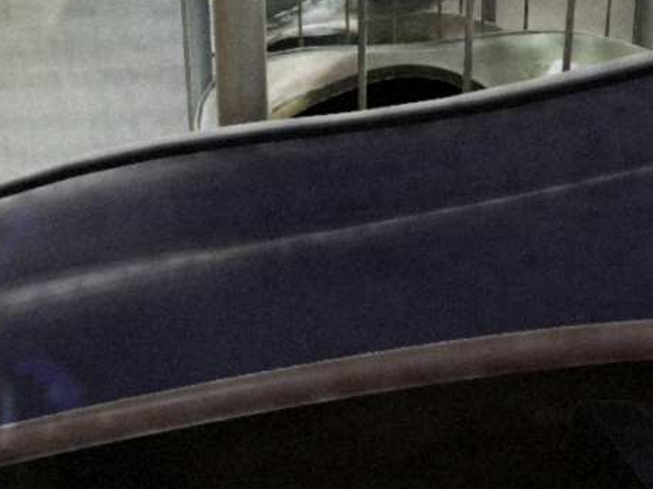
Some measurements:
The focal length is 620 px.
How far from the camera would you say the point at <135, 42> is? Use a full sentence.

The distance from the camera to the point at <135, 42> is 630 mm.

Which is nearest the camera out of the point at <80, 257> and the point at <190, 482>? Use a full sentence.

Of the point at <80, 257> and the point at <190, 482>, the lower depth value goes to the point at <80, 257>.

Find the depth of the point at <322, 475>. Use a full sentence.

From where the picture was taken, the point at <322, 475> is about 117 mm away.

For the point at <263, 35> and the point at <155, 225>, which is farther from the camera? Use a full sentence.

From the camera's viewpoint, the farther of the point at <263, 35> and the point at <155, 225> is the point at <263, 35>.

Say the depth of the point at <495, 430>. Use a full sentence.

The point at <495, 430> appears at a camera distance of 122 mm.

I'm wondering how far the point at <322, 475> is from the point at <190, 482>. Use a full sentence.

Taking depth into account, the point at <190, 482> and the point at <322, 475> are 25 mm apart.

